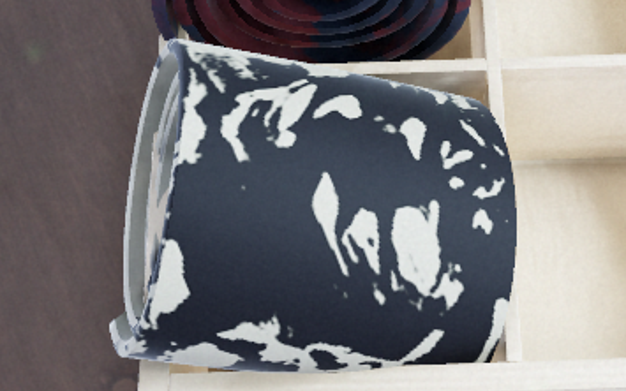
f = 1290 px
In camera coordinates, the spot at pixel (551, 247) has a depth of 34 cm.
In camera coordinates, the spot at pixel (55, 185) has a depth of 36 cm.
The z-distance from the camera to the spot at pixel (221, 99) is 26 cm.
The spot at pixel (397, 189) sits 27 cm from the camera.
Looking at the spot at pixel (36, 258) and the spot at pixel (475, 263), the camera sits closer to the spot at pixel (475, 263).
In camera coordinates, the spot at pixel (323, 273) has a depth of 26 cm.
